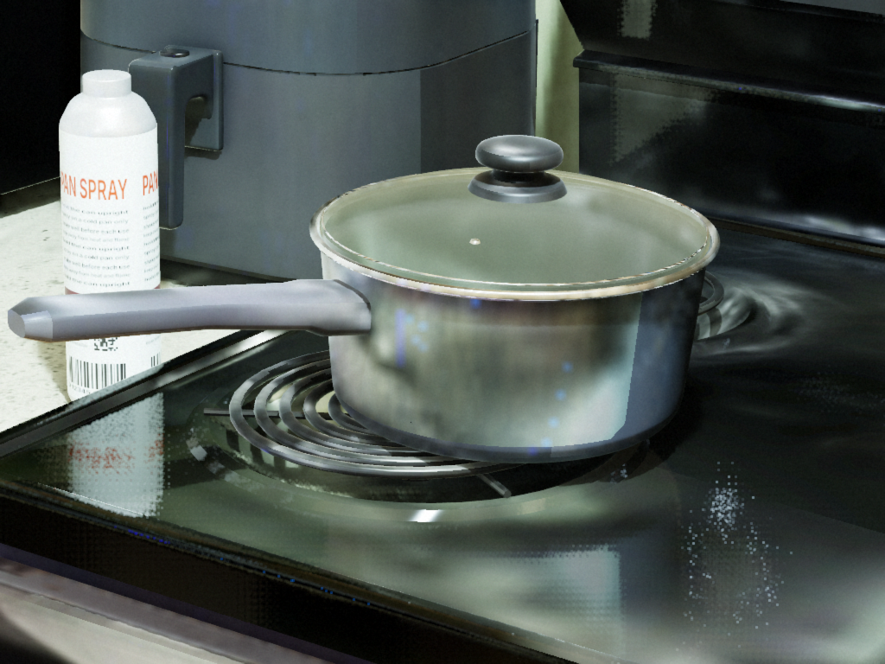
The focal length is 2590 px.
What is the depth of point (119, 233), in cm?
140.1
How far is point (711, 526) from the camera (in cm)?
117.3
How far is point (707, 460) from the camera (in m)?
1.250
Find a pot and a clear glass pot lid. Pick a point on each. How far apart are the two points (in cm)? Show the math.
Pot: pixel (423, 359), depth ≈ 117.6 cm
Clear glass pot lid: pixel (588, 237), depth ≈ 118.7 cm
Gap in the image plane ≈ 9.4 cm
Depth gap = 118.7 − 117.6 = 1.1 cm
Straight-line distance = √(gap in the image plane² + depth gap²) = √(9.4² + 1.1²) = 9.5 cm
